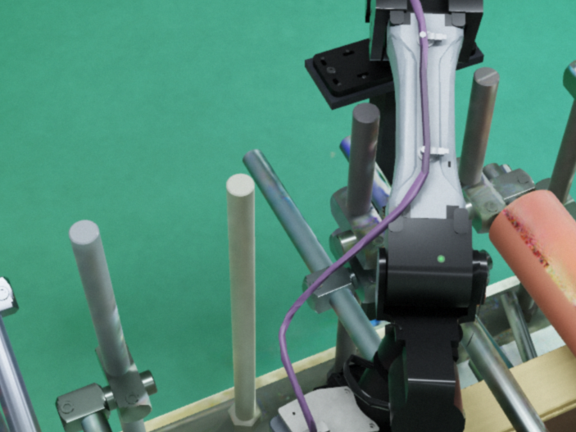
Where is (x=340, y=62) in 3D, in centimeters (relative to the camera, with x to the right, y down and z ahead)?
(6.4, -18.7, 133.2)

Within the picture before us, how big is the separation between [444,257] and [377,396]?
14.8cm

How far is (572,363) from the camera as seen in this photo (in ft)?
3.495

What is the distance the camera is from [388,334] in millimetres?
905

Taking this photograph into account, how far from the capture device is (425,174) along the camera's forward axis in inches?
33.51

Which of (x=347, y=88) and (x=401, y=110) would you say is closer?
(x=401, y=110)

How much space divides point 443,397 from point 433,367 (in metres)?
0.024

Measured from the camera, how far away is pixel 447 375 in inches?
31.97

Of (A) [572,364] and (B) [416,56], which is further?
(A) [572,364]

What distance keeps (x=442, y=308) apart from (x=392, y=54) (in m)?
0.216

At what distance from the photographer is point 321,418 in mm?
913

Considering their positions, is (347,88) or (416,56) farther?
(347,88)

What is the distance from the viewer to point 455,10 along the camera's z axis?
2.957ft

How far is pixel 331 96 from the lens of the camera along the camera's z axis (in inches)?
51.64

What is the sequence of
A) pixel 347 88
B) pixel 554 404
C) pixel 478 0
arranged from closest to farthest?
1. pixel 478 0
2. pixel 554 404
3. pixel 347 88

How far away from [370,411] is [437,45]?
1.024ft

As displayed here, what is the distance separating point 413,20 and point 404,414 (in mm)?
323

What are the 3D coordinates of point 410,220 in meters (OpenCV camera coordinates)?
(0.096, 0.003, 0.852)

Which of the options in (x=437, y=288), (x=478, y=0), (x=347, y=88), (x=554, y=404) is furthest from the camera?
(x=347, y=88)

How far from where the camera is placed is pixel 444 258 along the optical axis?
0.842 metres

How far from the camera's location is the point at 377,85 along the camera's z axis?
4.338 feet

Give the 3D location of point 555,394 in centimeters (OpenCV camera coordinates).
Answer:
(25.8, 17.3, 104.5)

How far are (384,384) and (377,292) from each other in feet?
0.288
